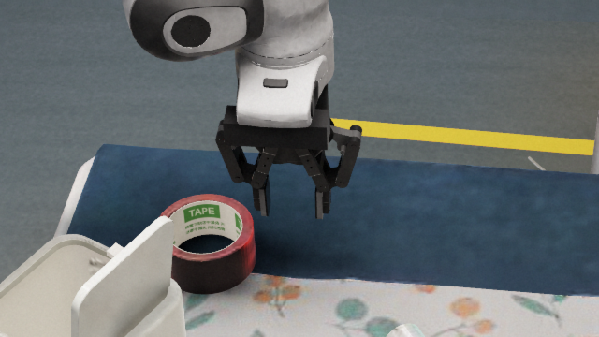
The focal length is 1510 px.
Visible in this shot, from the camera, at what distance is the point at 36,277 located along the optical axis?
1.346 meters

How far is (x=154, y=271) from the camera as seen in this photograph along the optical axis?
4.096 feet

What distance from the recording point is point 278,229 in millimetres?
1558

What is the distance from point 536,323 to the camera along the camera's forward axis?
4.746 feet

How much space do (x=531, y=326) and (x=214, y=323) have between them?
11.93 inches

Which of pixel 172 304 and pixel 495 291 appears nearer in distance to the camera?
pixel 172 304

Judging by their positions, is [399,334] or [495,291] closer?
[399,334]

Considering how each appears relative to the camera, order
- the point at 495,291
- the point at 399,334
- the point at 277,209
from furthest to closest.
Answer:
1. the point at 277,209
2. the point at 495,291
3. the point at 399,334

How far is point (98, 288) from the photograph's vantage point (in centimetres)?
117.1

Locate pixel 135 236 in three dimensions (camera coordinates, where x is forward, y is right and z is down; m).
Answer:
(1.558, -0.169, 0.070)

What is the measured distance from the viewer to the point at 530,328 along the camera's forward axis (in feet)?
4.732

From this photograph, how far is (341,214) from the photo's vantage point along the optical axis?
157.2cm

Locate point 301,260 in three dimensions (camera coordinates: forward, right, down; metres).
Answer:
(1.523, 0.002, 0.093)

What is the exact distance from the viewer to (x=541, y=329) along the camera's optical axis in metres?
1.441

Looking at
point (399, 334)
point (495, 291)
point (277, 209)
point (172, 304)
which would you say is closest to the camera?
point (172, 304)

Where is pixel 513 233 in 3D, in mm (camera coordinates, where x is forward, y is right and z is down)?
(1542, 218, 66)

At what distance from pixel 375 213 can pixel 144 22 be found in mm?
424

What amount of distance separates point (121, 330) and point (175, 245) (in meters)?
0.289

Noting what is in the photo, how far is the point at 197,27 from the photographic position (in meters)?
1.240

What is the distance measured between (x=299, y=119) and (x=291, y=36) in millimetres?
71

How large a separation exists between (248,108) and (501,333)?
1.146 ft

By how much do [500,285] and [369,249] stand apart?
0.453ft
